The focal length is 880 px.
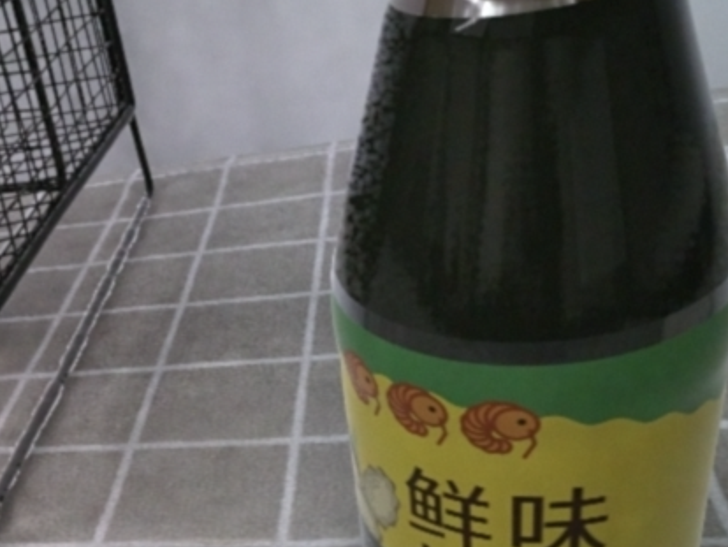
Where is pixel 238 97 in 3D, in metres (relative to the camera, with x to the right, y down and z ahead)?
(-0.062, -0.080, 0.415)

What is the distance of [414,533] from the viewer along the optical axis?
13.9 centimetres

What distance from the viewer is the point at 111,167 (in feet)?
1.412

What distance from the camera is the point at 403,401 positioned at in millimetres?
126

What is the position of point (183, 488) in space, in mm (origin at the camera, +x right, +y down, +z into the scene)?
(-48, 57, 224)

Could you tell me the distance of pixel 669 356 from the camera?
0.391 feet

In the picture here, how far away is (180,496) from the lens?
22.1cm

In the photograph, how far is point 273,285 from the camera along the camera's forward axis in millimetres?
313

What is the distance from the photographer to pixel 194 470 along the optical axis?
0.229 m

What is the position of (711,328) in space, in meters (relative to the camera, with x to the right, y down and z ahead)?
(0.041, 0.008, 0.122)

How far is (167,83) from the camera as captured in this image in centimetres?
41.1

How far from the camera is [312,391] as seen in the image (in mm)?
257

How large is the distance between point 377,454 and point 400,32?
61mm
